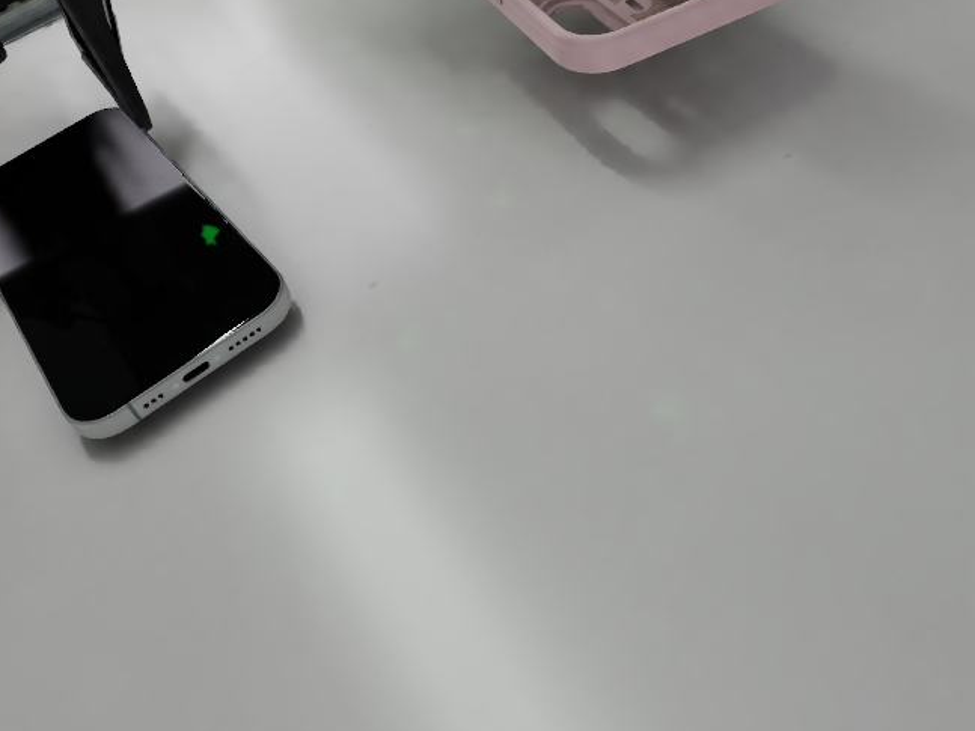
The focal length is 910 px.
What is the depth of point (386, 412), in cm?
23.1
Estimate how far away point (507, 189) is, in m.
0.28
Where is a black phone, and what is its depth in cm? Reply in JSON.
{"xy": [175, 288], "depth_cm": 27.0}
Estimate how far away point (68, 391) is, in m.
0.25
